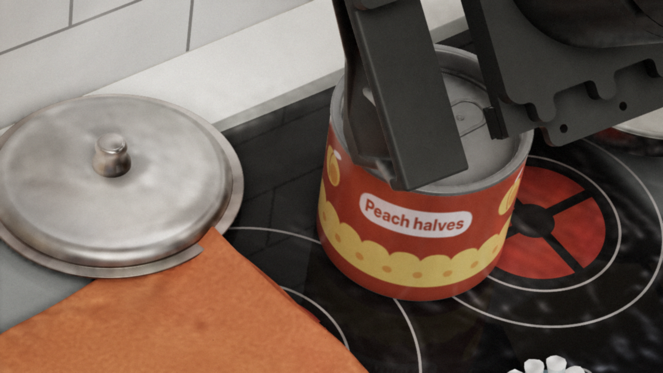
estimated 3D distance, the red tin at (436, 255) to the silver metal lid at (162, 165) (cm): 9.9
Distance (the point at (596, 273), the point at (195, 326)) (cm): 13.9
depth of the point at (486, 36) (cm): 60.6
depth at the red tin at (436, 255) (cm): 72.9
